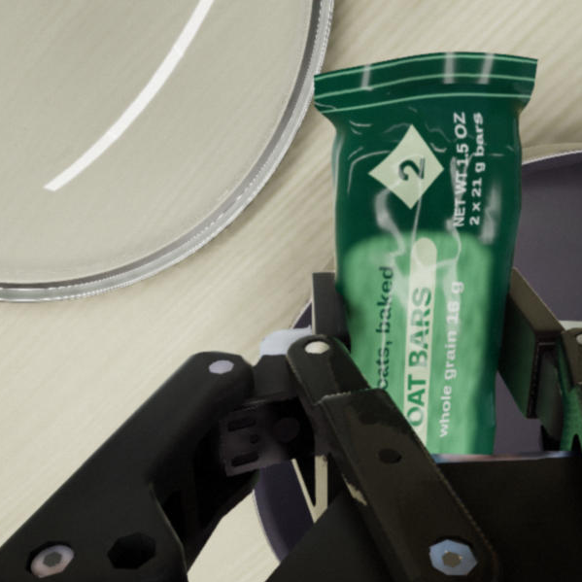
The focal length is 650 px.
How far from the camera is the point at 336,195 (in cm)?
14.2

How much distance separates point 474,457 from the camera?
0.326 feet

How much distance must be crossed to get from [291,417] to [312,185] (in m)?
0.184

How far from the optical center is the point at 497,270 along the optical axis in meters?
0.146

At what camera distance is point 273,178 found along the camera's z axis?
28.9cm

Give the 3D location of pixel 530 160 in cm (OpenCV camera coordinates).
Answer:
(8.4, -4.6, 22.6)

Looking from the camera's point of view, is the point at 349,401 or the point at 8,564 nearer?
the point at 8,564

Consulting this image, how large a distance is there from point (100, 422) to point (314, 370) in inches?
10.10

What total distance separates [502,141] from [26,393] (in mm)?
283

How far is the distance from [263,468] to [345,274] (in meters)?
0.162

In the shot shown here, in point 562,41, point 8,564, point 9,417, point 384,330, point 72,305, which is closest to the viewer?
point 8,564

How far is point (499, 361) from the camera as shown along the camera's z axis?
157 millimetres

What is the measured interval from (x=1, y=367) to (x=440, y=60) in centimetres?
27.6

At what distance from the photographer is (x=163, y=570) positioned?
0.078 meters

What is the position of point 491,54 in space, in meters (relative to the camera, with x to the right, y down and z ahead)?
(0.043, -0.051, 0.139)

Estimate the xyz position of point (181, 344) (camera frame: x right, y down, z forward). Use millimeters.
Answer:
(-55, 27, 325)

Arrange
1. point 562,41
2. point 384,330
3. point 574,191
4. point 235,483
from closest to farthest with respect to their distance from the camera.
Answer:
1. point 235,483
2. point 384,330
3. point 562,41
4. point 574,191

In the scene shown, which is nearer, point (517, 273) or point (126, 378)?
point (517, 273)

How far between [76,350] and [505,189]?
0.247 metres

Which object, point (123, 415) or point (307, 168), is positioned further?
point (123, 415)

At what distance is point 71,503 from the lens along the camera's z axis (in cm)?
8.8

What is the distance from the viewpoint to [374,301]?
0.149 metres

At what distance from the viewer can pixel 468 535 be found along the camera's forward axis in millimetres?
75
